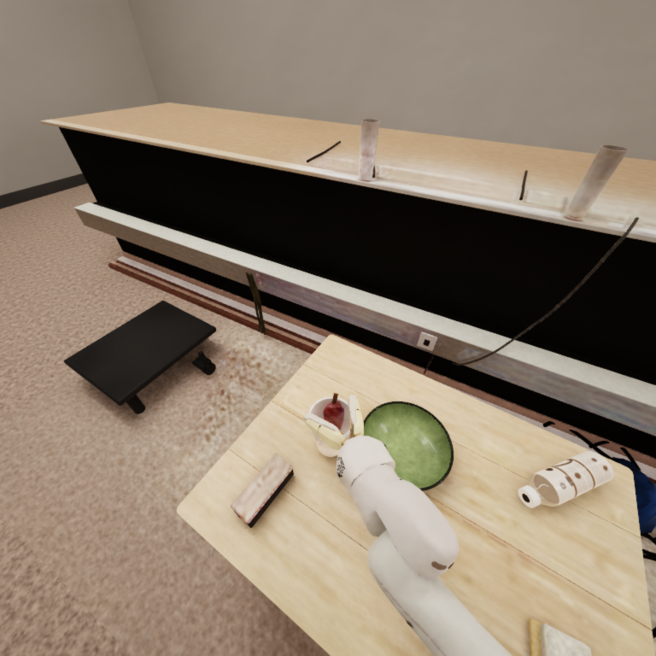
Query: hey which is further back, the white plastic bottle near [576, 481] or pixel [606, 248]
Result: Pixel [606, 248]
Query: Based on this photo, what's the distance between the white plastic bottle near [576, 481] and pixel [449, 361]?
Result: 69.1 centimeters
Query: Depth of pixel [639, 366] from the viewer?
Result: 91.4 centimeters
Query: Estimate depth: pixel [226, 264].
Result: 137.6 centimeters
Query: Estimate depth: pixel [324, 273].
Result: 130.5 centimeters
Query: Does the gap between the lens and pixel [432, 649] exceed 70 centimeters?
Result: No
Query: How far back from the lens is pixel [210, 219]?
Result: 144.7 centimeters
